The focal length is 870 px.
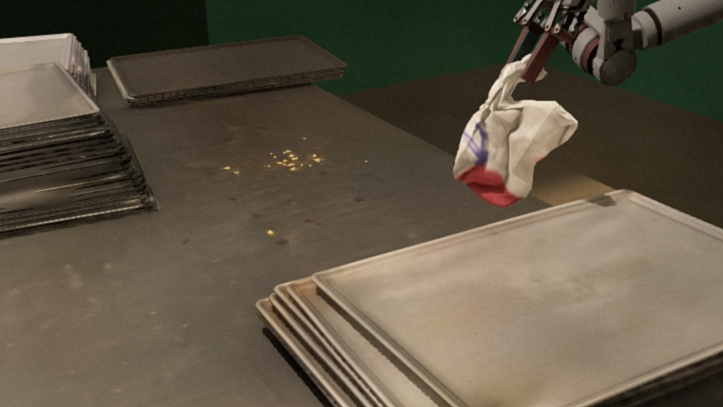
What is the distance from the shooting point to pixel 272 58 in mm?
1975

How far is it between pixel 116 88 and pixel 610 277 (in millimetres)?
1294

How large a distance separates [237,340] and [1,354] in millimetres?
255

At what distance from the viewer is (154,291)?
1.07m

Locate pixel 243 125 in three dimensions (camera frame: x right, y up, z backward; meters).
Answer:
(-0.221, 0.146, -1.639)

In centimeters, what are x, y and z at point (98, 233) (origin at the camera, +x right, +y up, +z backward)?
(-36.8, -4.2, -122.4)

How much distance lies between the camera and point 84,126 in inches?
47.51

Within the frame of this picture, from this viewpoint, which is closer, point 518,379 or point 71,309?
point 518,379

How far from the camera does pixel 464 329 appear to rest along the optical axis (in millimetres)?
848

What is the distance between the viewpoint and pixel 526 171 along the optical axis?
3.621 feet

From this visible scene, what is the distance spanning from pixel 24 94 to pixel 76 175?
0.19m

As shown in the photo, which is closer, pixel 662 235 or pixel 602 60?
pixel 662 235

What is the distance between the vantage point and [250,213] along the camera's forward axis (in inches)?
49.97

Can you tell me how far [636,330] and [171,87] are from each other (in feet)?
3.97

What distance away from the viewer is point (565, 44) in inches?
54.46

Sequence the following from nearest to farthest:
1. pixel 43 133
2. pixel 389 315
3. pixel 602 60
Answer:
pixel 389 315
pixel 43 133
pixel 602 60

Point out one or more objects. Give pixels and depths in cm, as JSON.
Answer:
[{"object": "white cloth", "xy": [503, 148], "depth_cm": 109.7}, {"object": "silver baking tray", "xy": [562, 296], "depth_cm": 90.1}]

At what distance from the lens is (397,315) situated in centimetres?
87.8
